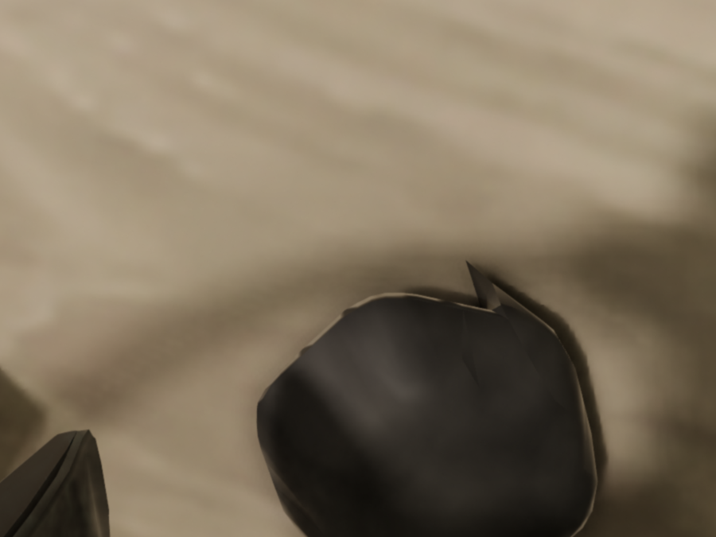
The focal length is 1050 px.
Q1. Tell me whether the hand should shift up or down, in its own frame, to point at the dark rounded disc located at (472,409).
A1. down

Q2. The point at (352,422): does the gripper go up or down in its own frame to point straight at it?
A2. down

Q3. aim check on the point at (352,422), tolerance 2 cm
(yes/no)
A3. No

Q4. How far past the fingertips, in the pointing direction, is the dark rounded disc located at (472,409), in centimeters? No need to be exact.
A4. 4

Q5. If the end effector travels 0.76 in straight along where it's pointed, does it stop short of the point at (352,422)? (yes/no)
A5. Yes

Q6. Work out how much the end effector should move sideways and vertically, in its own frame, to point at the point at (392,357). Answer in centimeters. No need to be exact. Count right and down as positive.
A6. (-1, 2)

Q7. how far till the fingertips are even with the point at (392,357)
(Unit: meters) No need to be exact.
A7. 0.05

